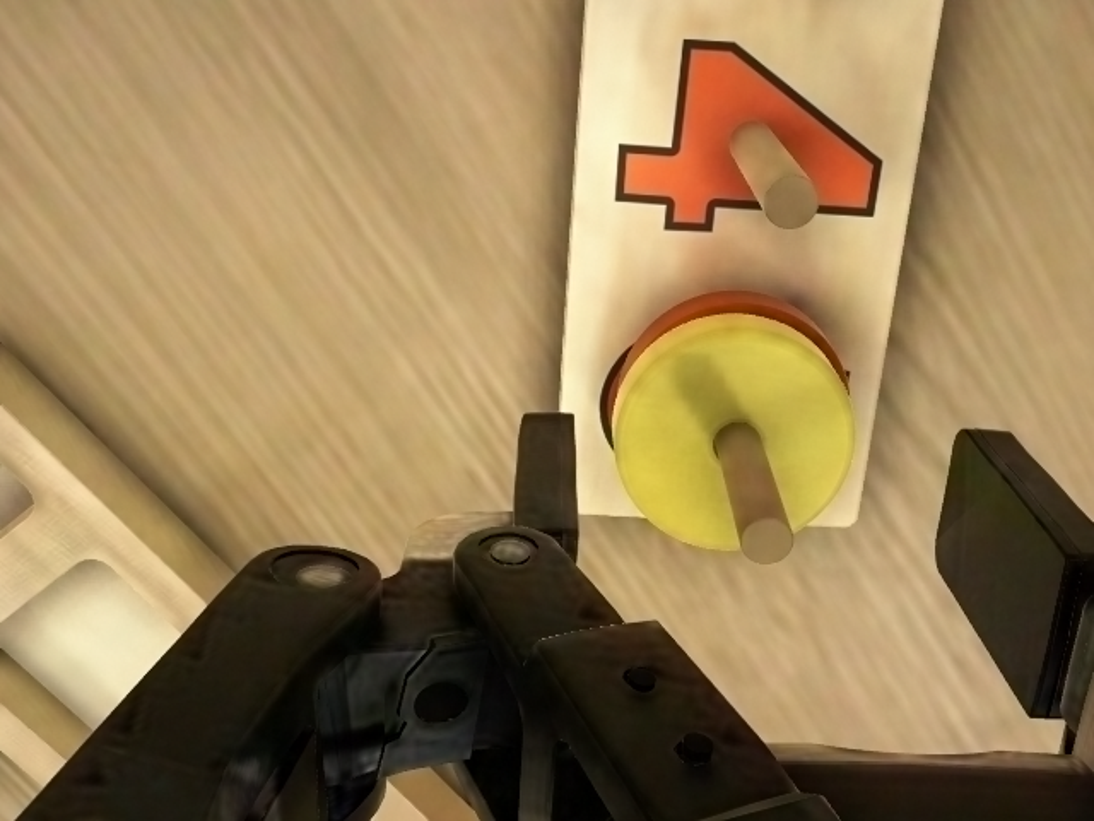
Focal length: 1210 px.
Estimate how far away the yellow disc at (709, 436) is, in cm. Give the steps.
Real size ≈ 3.6 cm
Edge pixels: (615, 464), (849, 395)
Size in the image = √((849 - 615)² + (464 - 395)²) = 244 px
Depth = focal length · real size / size in the image = 1210 · 3.6 / 244 = 17.9 cm
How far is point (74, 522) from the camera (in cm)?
21.1
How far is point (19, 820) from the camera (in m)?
0.08
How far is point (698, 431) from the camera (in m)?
0.18
